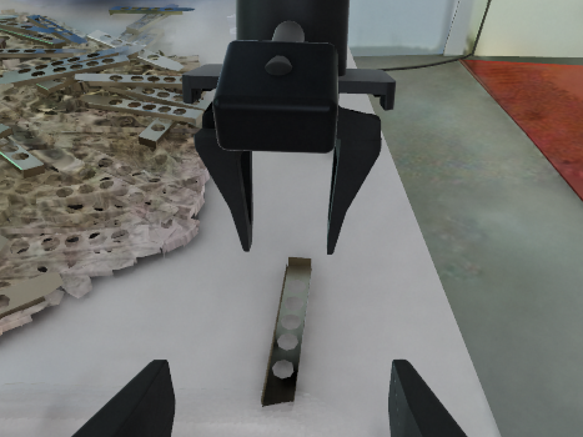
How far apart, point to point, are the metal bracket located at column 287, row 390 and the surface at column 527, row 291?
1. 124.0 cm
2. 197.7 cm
1.

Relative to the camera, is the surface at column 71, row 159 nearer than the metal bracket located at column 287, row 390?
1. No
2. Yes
1.

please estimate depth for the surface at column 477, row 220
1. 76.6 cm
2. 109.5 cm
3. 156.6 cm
3.

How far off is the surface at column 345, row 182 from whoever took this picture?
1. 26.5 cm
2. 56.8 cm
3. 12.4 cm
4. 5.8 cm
1.

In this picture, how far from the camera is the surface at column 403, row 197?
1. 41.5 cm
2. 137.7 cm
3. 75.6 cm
1.

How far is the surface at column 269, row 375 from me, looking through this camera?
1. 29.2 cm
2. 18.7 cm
1.

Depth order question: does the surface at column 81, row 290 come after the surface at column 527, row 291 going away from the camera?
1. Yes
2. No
2.

